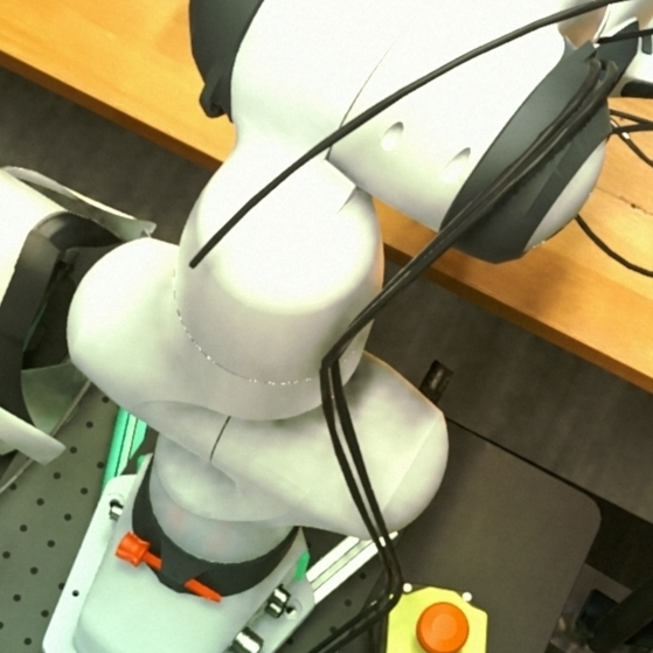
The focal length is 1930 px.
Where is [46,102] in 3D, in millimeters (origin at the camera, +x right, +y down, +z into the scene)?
(-384, -308, 2641)

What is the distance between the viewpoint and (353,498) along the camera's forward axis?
3.667 ft

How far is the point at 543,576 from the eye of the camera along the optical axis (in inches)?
62.81

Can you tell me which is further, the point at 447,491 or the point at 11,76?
the point at 11,76

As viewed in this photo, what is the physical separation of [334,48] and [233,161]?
0.292 feet

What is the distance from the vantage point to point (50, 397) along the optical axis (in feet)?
5.125

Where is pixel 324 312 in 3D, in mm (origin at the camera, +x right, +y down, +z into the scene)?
(-1, -7, 941)

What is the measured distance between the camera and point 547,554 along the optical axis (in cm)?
160.3

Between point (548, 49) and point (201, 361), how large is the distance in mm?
256

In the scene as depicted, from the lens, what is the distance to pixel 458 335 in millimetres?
2596

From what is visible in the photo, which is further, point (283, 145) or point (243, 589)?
point (243, 589)

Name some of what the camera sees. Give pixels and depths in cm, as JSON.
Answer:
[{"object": "white curved shell", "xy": [20, 238], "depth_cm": 141.4}]

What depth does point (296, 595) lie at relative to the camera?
149.8 centimetres

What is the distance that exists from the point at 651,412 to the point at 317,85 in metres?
1.766

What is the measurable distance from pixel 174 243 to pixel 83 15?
2.915 ft

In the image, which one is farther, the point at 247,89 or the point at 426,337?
the point at 426,337

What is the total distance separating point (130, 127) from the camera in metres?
1.706

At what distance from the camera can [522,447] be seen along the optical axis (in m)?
2.548
